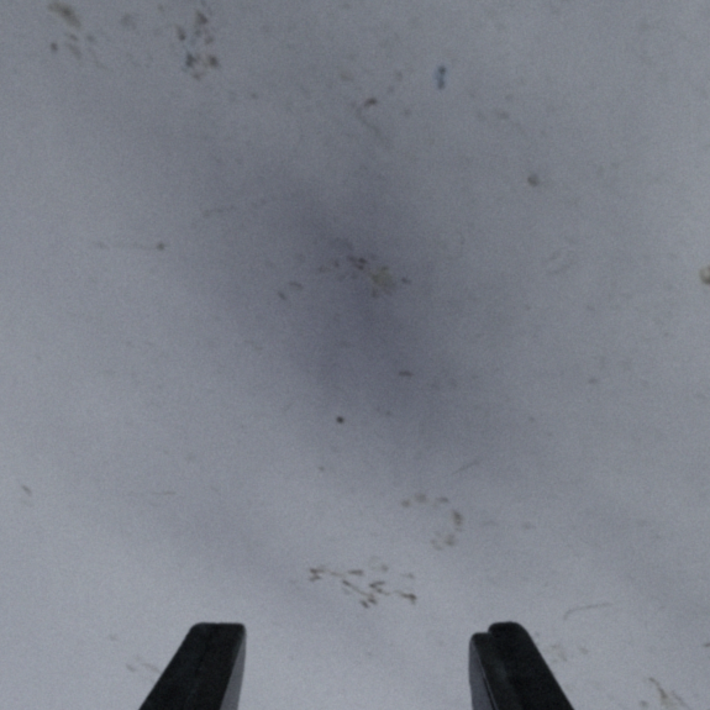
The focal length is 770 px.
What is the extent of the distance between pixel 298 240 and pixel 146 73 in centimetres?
5.0

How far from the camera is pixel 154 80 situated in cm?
16.8

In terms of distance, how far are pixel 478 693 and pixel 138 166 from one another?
5.37 inches

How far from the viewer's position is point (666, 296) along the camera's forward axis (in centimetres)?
16.9

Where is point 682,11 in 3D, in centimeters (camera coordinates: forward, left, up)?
(13.4, -5.8, 6.1)

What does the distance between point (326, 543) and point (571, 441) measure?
0.095 meters

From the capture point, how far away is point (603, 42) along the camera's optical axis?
140 millimetres

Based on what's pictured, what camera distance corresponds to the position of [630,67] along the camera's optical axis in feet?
0.464

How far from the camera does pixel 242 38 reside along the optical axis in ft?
0.516

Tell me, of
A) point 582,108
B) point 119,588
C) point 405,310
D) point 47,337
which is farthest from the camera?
point 119,588

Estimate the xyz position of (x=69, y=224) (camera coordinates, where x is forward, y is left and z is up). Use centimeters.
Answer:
(20.0, 7.4, 3.4)

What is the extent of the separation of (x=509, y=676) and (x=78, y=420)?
0.585ft

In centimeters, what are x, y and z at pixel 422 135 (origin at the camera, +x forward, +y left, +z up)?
(16.0, -1.4, 4.6)

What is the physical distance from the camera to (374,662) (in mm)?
296

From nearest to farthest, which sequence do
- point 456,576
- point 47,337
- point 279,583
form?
point 47,337, point 456,576, point 279,583

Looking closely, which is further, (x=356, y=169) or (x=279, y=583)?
(x=279, y=583)

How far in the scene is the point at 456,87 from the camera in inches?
5.99

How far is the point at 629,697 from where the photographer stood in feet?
0.876

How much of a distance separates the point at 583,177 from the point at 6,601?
0.311 metres

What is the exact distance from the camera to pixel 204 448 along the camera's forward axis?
0.796ft

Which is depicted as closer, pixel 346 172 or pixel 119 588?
pixel 346 172

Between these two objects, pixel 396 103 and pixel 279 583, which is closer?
pixel 396 103

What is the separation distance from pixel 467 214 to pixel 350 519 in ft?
0.383
